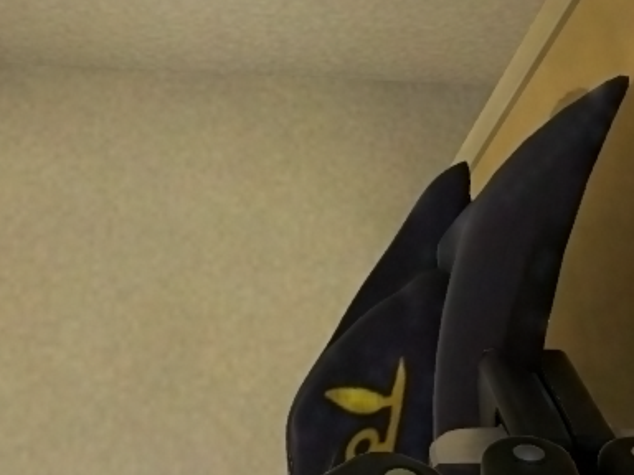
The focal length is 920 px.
Please compare the dark navy cap @ (425, 383) and point (438, 215) and say which is nearer to the camera. Answer in a sentence.
Comparing how far the dark navy cap @ (425, 383) and point (438, 215) are from the camera, the nearer is the dark navy cap @ (425, 383).

Is it point (400, 378) or point (420, 112) that's closer to the camera? Answer in a sentence.
Of point (400, 378) and point (420, 112), the shallower in depth is point (400, 378).

Quick one: depth of point (477, 297)? (Unit: cm) Answer in a sentence.
As far as I can tell, point (477, 297) is 17.4 cm from the camera.

How far off is point (45, 112) from whoever took this picture? (Unit: cm) Tell me briefly.
Point (45, 112) lies at roughly 60.7 cm from the camera.

